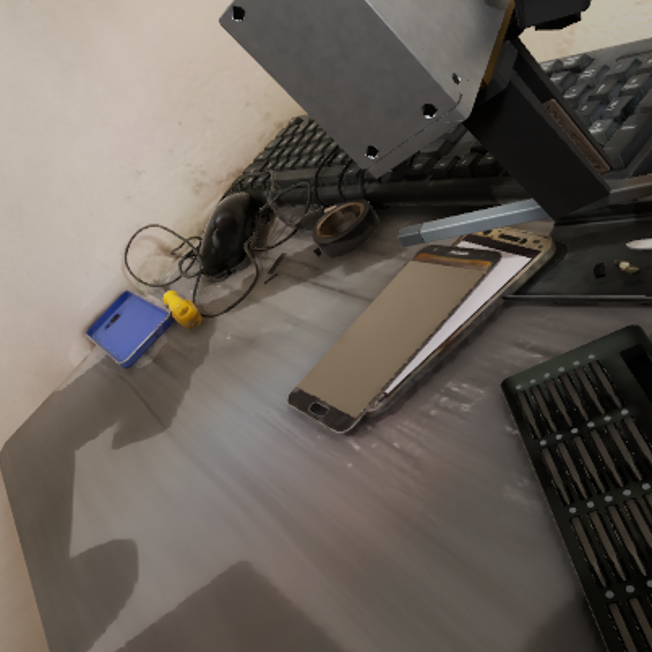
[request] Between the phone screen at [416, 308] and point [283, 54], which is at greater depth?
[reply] phone screen at [416, 308]
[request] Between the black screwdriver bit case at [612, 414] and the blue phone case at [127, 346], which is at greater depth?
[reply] blue phone case
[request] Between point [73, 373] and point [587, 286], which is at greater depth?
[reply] point [73, 373]
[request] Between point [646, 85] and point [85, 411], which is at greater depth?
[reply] point [85, 411]
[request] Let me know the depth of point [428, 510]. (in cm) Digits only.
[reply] 30.7
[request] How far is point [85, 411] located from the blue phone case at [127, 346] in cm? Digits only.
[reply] 7.9
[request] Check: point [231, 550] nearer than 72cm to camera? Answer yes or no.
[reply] Yes.
